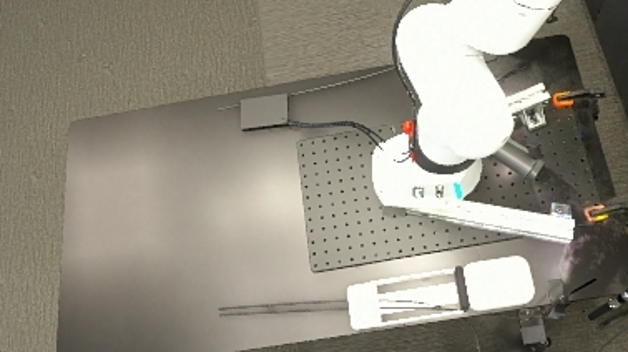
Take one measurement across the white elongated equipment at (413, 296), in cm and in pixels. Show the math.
Physical span ≈ 35.6 cm
Edge pixels: (349, 307), (531, 278)
Span in the image = √((531 − 349)² + (307 − 278)²) = 184 px
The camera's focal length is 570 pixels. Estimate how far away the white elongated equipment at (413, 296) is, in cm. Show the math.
Distance = focal length × physical span / span in the image = 570 × 35.6 / 184 = 110.3 cm
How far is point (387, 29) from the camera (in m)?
2.283
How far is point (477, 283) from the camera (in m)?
1.086
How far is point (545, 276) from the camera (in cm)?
113.8
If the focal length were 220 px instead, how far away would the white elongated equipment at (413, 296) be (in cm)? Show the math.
Distance = focal length × physical span / span in the image = 220 × 35.6 / 184 = 42.6 cm
